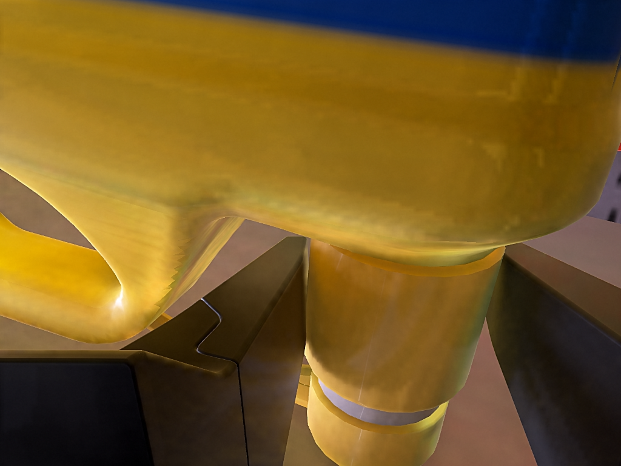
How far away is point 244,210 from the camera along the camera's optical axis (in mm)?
74

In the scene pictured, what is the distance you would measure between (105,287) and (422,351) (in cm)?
7.2

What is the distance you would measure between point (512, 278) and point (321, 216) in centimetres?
4.2

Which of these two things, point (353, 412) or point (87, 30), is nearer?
point (87, 30)

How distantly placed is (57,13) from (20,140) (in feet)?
0.059

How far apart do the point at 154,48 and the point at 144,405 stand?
0.040 metres

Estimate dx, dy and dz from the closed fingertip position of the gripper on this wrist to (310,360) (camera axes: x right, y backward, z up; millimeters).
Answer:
(-14, 9, -18)

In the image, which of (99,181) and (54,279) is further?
(54,279)

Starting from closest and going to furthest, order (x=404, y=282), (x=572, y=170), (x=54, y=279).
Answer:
1. (x=572, y=170)
2. (x=404, y=282)
3. (x=54, y=279)

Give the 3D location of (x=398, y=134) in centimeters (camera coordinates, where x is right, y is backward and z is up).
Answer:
(0.9, -5.6, 1.0)

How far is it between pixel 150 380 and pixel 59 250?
0.110 m

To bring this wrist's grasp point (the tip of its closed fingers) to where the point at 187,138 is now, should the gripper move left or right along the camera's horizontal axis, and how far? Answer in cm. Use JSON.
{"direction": "left", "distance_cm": 2.8}

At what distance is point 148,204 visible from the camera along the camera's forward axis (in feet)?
0.244

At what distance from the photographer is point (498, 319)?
0.097 meters

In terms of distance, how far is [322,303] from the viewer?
0.310ft

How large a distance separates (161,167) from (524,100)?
0.040 metres

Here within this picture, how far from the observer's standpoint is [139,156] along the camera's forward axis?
0.067 metres

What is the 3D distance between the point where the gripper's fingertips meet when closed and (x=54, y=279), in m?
0.073

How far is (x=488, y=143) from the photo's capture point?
54 millimetres

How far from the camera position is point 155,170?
0.220ft

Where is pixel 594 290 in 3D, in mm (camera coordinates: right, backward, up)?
(39, -78, -8)

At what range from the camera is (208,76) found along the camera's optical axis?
0.060 m

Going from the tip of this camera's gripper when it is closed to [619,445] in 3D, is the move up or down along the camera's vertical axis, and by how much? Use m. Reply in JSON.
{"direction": "down", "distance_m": 0.019}

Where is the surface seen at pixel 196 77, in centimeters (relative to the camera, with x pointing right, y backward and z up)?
(-1.2, -6.1, 1.7)

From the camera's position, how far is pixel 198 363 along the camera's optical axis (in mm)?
60

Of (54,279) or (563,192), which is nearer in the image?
(563,192)

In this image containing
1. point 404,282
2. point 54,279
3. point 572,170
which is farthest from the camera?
point 54,279
